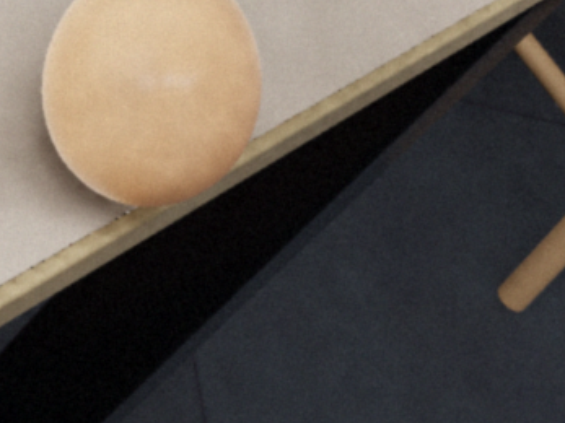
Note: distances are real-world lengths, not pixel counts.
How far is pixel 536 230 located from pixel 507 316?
117mm

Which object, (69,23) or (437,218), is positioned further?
(437,218)

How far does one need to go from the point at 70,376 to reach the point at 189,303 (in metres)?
0.08

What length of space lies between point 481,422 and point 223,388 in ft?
0.79

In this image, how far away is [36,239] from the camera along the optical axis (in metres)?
0.35

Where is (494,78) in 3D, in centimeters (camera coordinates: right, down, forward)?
(19.7, -12.4, 185.0)

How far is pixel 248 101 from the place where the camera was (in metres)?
0.35

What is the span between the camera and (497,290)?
66.49 inches

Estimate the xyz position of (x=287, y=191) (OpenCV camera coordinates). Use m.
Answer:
(0.002, -0.007, 0.691)

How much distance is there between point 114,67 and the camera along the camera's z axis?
34.1 centimetres

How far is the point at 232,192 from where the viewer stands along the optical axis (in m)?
0.71

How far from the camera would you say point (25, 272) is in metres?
0.35

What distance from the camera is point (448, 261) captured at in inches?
65.94

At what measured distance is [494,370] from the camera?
64.27 inches

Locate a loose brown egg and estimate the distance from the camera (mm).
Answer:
(178, 54), 342 mm

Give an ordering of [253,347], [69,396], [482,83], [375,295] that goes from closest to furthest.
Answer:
[69,396], [253,347], [375,295], [482,83]

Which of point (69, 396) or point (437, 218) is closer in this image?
point (69, 396)

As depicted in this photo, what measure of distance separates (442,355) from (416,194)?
0.16 meters
